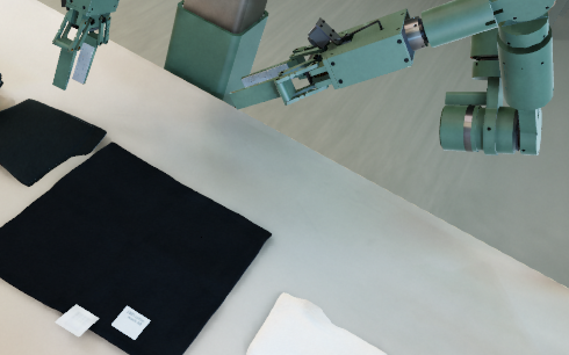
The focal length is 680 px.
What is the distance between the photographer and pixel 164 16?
9.436ft

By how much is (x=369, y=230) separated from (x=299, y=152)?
203 mm

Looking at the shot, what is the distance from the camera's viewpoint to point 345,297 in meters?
1.026

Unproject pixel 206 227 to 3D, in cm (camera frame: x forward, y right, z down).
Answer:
(103.8, -12.1, 7.8)

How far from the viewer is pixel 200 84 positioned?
1.356m

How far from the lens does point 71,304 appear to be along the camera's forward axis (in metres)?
0.867

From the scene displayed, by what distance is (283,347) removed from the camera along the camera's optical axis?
0.913 meters

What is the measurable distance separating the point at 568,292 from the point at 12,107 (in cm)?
98.9

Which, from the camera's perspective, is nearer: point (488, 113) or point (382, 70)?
point (382, 70)

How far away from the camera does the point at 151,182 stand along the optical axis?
1.073m

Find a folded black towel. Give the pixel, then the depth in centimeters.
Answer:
[36,133], 106.0 centimeters

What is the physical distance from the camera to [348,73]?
0.773 m

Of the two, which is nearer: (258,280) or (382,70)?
(382,70)

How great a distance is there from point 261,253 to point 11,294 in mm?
367

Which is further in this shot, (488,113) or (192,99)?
(192,99)

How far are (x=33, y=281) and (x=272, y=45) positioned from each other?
2.220 m

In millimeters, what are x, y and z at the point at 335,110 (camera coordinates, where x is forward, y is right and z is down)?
(2729, 202, -270)

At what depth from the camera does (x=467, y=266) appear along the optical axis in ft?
3.798
